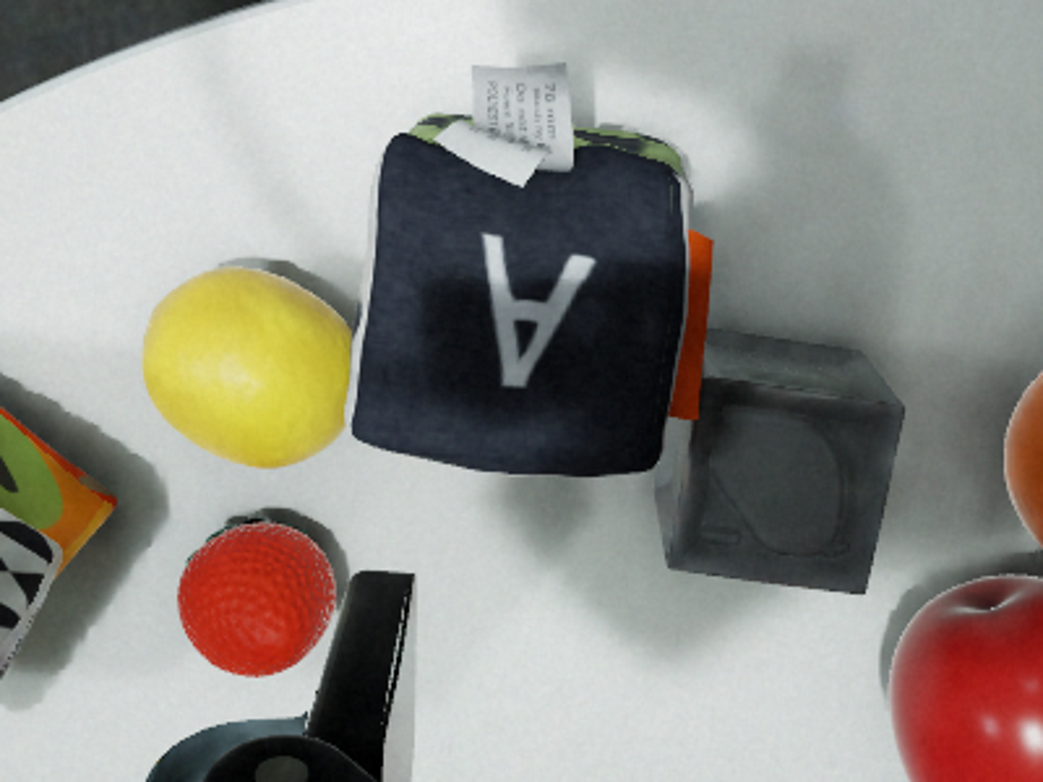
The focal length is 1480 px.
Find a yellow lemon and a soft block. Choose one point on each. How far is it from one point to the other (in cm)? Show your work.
Yellow lemon: pixel (241, 361), depth ≈ 37.9 cm
Soft block: pixel (533, 314), depth ≈ 35.0 cm
Offset across the image ≈ 7.7 cm
Depth offset = 37.9 − 35.0 = 2.9 cm
Distance = √(offset across the image² + depth offset²) = √(7.7² + 2.9²) = 8.2 cm
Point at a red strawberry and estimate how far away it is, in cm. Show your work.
Position in the image: (235, 582)
Edges: (199, 654), (312, 541)
Apparent size = √((312 − 199)² + (654 − 541)²) = 160 px
Actual size ≈ 4.3 cm
Depth = focal length × actual size ÷ apparent size = 1480 × 4.3 ÷ 160 = 39.8 cm
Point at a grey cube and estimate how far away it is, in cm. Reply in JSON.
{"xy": [778, 480], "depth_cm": 38.7}
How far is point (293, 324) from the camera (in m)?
0.388
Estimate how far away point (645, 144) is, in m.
0.397
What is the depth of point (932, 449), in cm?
44.2
